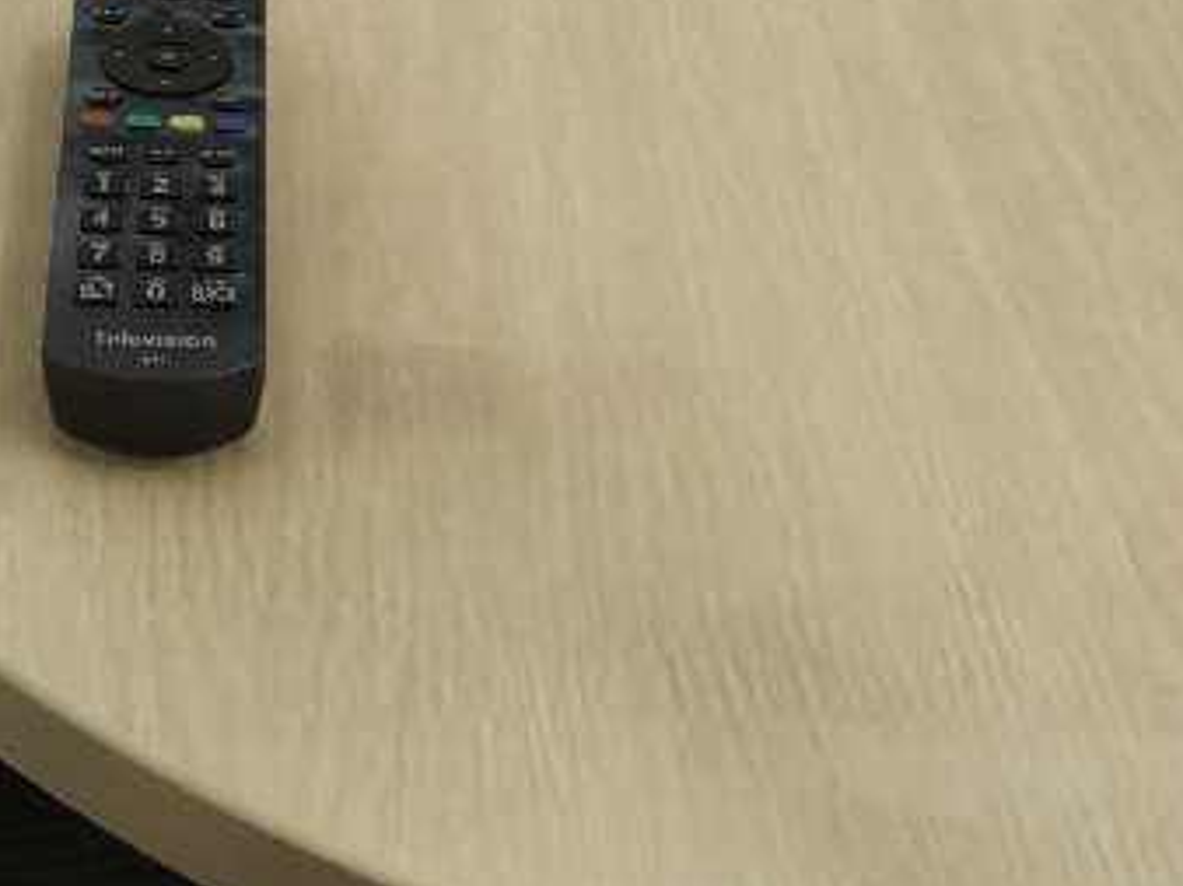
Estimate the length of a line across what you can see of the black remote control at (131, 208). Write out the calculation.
Physical span ~ 4.6 cm
Opposite edges: (53, 208), (265, 208)
Apparent span = 265 - 53 = 212 px
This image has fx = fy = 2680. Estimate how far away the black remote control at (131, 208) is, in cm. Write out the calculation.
Distance from the camera = focal length * physical span / apparent span = 2680 * 4.6 / 212 = 58.2 cm
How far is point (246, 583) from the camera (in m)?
0.537
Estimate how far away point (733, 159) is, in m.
0.656
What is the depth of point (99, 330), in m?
0.551
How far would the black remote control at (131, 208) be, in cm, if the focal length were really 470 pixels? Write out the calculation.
Distance from the camera = focal length * physical span / apparent span = 470 * 4.6 / 212 = 10.2 cm
